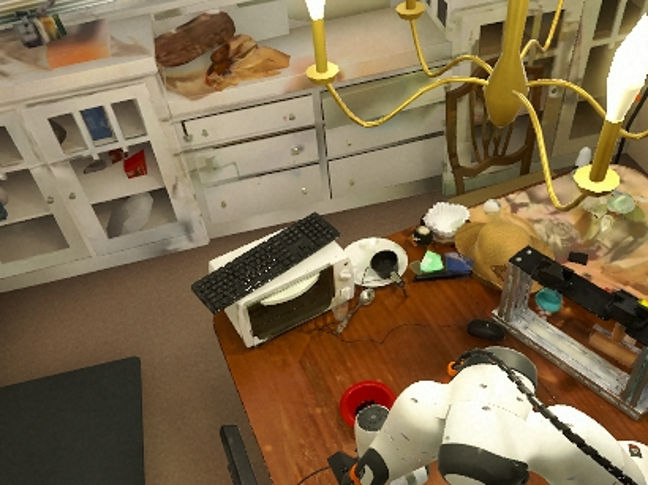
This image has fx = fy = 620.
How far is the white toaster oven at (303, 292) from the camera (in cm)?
180.4
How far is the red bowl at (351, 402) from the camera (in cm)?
166.8
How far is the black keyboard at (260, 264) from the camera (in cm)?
185.6
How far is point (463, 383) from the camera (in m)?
0.898
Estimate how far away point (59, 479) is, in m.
2.505
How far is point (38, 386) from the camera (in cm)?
282.5
